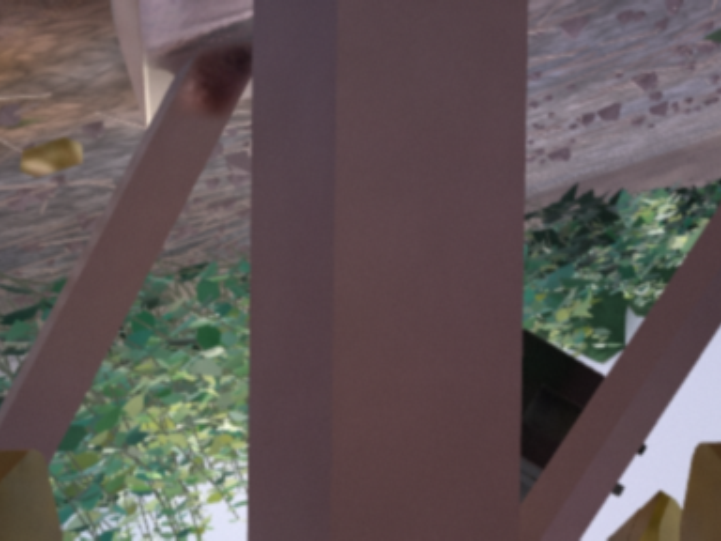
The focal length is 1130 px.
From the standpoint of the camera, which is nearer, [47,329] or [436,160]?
[436,160]

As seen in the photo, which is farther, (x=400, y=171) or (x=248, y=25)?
(x=248, y=25)

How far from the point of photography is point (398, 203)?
0.086 metres

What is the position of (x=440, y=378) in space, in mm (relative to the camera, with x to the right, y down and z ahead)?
(6, 8, 88)

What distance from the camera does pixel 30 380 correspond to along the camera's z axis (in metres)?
0.241

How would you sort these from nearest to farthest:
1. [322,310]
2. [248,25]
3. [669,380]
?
1. [322,310]
2. [248,25]
3. [669,380]

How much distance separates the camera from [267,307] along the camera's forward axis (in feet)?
0.313

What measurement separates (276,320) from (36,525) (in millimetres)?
27

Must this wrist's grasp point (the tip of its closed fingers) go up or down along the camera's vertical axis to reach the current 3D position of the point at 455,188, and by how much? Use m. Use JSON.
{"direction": "up", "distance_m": 0.025}

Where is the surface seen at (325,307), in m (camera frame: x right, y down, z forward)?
(-0.003, 0.003, 0.085)

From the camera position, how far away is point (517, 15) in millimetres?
91

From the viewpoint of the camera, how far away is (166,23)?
222mm

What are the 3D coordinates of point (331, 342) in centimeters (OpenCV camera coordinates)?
(-0.2, 0.5, 8.4)

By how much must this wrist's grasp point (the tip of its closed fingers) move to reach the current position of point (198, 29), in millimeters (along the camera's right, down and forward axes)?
(-34, -69, 135)

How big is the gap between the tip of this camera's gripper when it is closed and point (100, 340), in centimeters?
16.1

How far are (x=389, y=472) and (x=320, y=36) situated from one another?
0.034m

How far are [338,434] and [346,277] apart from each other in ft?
0.039

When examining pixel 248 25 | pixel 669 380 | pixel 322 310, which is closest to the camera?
pixel 322 310

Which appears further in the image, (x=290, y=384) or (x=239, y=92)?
(x=239, y=92)

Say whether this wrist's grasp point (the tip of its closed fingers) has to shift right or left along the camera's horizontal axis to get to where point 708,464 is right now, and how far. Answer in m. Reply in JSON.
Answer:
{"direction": "right", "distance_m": 0.028}

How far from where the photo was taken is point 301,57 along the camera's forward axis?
3.50 inches

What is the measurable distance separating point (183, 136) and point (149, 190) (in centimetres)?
1.4

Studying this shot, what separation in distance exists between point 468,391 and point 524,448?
0.291m

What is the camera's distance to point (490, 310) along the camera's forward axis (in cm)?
9.0

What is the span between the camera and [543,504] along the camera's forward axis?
274 mm

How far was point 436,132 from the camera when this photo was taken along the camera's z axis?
3.44 inches
